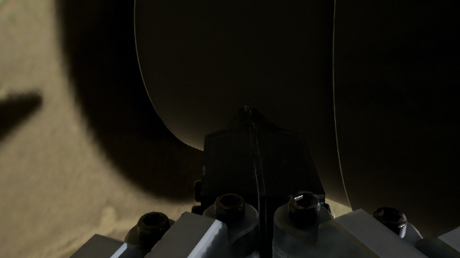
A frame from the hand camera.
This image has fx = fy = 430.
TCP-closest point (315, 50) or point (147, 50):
point (315, 50)
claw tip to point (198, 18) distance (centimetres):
6.5
